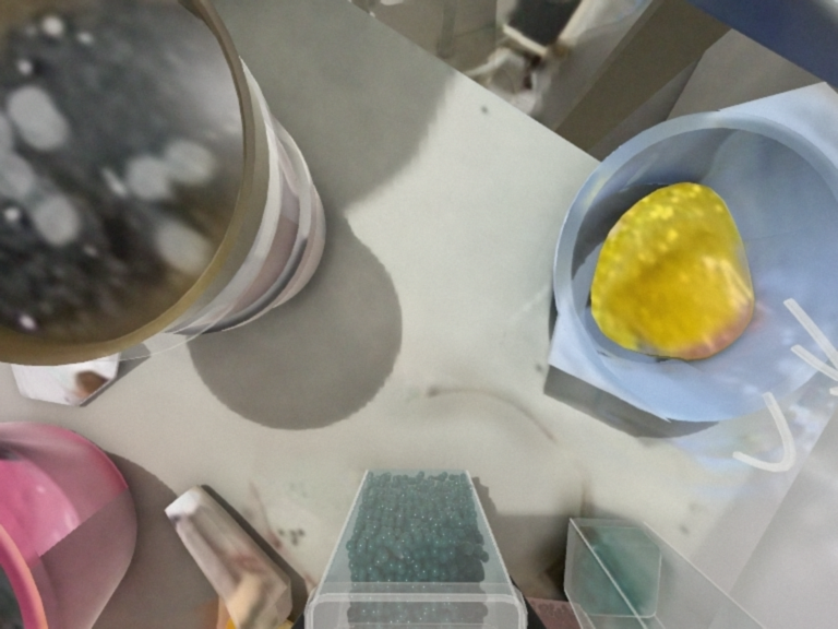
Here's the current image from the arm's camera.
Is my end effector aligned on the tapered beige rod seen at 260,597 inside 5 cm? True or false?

false

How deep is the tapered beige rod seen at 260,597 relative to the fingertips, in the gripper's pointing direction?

3.9 cm or so.

